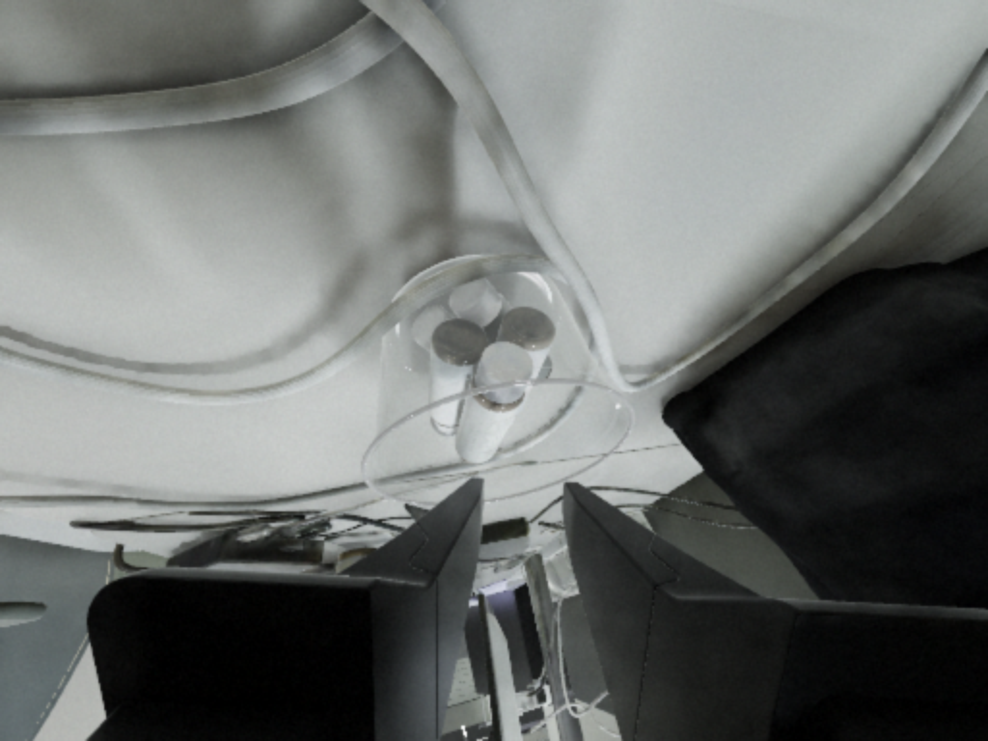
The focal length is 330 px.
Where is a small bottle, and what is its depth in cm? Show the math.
Position in the image: (483, 440)
Edge pixels: (463, 409), (505, 432)
Size in pixels = √((505 − 463)² + (432 − 409)²) = 48 px
Physical size ≈ 2.2 cm
Depth = focal length × physical size / size in pixels = 330 × 2.2 / 48 = 15.1 cm
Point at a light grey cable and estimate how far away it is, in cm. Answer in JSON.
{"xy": [47, 114], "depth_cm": 8.7}
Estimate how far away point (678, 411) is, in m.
0.291
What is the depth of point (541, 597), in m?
0.879
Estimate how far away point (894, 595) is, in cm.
18.3
